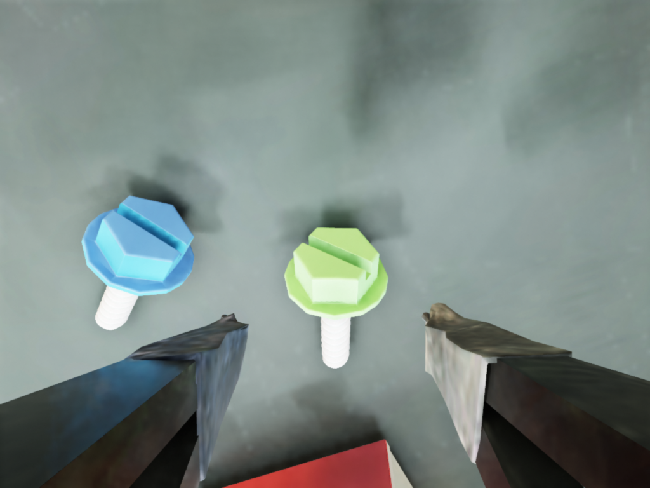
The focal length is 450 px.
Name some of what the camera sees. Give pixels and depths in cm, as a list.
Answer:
- green screw (334, 260): 14.2 cm
- blue screw (139, 232): 13.8 cm

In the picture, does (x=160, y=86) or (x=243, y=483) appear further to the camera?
(x=243, y=483)

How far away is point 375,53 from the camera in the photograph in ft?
0.446

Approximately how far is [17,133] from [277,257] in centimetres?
9.6

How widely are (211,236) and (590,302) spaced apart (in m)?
0.149

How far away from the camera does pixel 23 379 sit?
201 millimetres

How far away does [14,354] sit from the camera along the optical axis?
194mm

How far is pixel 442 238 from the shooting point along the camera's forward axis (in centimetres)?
16.5

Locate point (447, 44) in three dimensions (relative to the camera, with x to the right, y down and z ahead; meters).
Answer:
(0.036, -0.060, 0.134)

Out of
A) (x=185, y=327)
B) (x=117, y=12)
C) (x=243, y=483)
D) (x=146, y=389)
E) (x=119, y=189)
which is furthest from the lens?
(x=243, y=483)

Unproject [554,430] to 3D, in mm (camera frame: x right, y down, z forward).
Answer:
(30, 24, 59)

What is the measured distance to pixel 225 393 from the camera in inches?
3.64

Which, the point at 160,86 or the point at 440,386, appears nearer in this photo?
the point at 440,386

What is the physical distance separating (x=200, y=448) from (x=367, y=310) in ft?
0.238

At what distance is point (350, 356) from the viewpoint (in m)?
0.192

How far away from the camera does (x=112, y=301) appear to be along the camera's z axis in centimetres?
16.2

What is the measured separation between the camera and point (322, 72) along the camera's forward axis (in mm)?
139

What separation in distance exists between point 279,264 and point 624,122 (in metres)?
0.125
